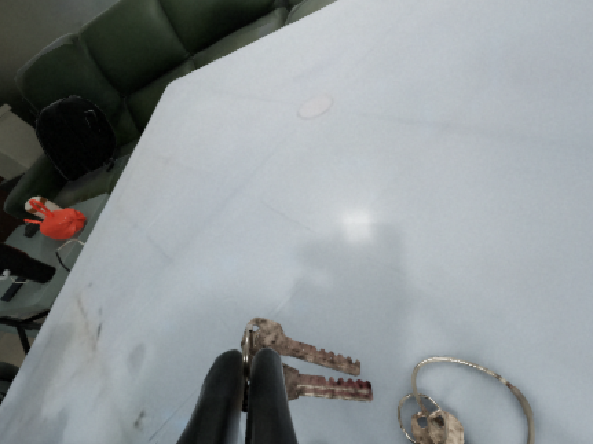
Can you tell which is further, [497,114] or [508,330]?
[497,114]

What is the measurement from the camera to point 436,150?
0.24 m

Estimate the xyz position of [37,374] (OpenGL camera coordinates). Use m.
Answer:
(-0.288, -0.169, -0.253)

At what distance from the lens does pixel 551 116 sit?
0.22 metres

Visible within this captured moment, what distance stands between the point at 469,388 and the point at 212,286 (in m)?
0.20

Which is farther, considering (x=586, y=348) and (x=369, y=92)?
(x=369, y=92)

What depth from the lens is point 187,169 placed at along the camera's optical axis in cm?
38.0

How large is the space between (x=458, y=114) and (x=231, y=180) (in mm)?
256

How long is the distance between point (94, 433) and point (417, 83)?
1.545 feet

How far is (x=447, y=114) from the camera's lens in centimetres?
25.9

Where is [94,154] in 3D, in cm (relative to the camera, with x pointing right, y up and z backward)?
(-122.1, 40.5, -138.2)

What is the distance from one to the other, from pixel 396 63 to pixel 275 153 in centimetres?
19.8

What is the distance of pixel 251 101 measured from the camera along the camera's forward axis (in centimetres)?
43.1

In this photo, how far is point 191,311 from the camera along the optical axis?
23.2 cm

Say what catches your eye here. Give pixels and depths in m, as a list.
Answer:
- small keys (450, 433): 0.134 m
- black backpack (61, 138): 1.331 m
- black tumbler (13, 265): 0.779 m
- red plastic bag (55, 230): 0.937 m

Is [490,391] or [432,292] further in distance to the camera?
[432,292]

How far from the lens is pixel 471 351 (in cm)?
15.4

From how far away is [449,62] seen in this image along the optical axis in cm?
30.2
